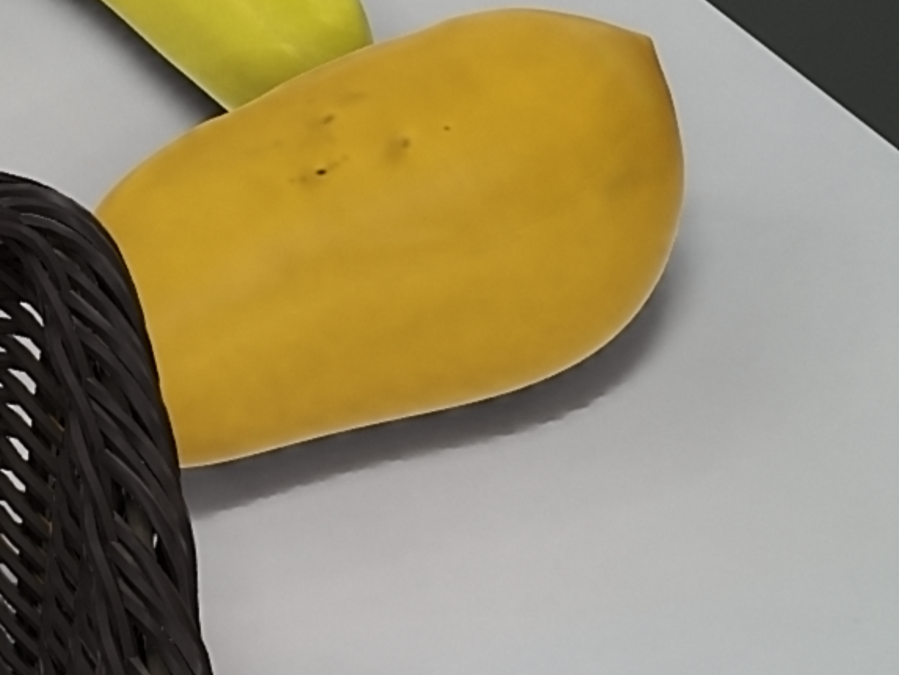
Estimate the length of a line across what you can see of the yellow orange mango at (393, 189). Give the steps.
Physical size ≈ 6.2 cm
Endpoints: (348, 55), (467, 403)
Size in pixels = √((467 - 348)² + (403 - 55)²) = 368 px
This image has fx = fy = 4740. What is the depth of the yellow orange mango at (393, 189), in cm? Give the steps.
Depth = focal length × physical size / size in pixels = 4740 × 6.2 / 368 = 79.9 cm
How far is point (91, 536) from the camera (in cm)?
63.6
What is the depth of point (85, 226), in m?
0.687
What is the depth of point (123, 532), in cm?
63.5
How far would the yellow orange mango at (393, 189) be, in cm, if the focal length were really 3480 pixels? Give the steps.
Depth = focal length × physical size / size in pixels = 3480 × 6.2 / 368 = 58.6 cm
